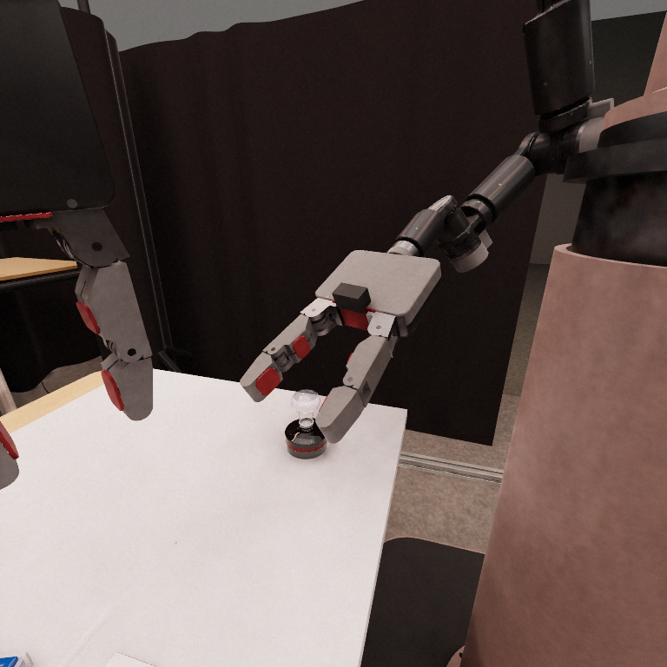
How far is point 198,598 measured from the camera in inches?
10.00

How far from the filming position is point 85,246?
8.46 inches

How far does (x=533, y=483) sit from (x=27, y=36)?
0.419 m

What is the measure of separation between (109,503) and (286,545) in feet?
0.616

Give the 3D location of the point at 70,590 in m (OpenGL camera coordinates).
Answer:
(-0.203, -0.199, -0.260)

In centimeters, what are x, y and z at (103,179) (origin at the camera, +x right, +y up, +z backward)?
(-14.5, 9.7, -21.2)

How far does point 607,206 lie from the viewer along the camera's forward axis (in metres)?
0.197

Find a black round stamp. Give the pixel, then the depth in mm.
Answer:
[306,405], 377 mm

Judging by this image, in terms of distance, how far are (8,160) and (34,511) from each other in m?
0.326

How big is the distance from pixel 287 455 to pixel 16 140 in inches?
13.81

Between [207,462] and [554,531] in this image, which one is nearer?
[554,531]

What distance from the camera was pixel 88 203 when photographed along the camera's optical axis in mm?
209

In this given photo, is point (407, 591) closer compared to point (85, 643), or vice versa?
point (85, 643)

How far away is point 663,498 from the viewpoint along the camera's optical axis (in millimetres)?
192

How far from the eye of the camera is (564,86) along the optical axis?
1.636 feet

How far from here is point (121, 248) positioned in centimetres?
23.0

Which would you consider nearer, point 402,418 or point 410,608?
point 402,418

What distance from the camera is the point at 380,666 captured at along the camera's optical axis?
1.597ft
